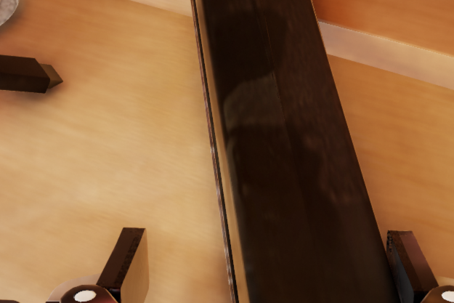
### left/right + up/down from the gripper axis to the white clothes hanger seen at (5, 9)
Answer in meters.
Left by 0.115 m; up by 0.061 m

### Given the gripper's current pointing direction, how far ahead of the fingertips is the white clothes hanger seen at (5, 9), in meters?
0.101 m

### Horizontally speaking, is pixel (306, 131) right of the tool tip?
Yes

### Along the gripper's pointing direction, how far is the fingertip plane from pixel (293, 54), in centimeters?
4.1 cm

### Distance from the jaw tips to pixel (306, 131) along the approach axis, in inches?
0.6 in

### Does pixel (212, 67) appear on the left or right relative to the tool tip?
Left

